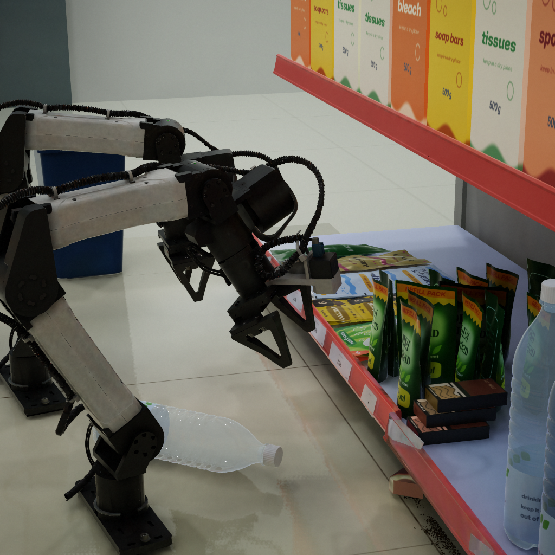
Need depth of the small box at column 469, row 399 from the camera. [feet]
Roughly 4.8 ft.
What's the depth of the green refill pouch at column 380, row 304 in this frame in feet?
Roughly 5.3 ft.
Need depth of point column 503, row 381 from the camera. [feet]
Roughly 5.0 ft.
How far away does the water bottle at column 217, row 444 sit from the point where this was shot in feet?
Roughly 5.1 ft.
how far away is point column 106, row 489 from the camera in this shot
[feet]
Roughly 4.7 ft.
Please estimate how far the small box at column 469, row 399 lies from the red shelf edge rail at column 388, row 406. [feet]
Roughly 0.4 ft.
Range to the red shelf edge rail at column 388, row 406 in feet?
Roughly 5.0 ft.
